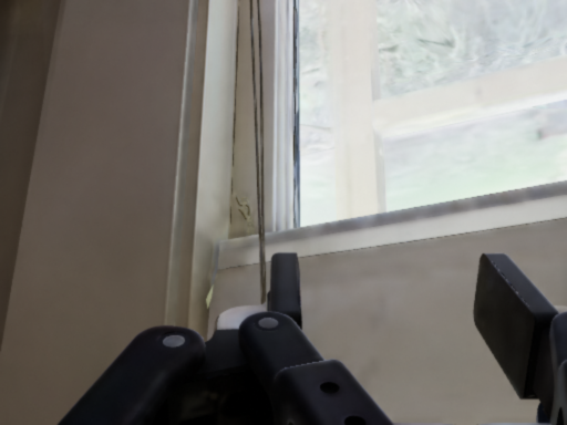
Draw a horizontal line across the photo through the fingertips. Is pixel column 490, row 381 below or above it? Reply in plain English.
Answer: Pixel column 490, row 381 appears below the fingertips in the photo.
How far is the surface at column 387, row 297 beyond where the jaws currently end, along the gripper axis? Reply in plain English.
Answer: 17.1 cm more.
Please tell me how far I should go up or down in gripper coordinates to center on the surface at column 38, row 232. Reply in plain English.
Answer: Move 9.8 cm down.
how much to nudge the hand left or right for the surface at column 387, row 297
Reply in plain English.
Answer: Around 3.4 cm to the right.
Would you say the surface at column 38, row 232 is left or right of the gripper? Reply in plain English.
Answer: Left for the surface at column 38, row 232.
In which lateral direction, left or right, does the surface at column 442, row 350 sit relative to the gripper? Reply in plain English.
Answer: The answer is right.
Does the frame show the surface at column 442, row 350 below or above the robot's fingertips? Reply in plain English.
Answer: In the frame, the surface at column 442, row 350 is below the robot's fingertips.
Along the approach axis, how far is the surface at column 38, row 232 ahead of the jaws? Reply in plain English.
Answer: It's 29.6 cm.
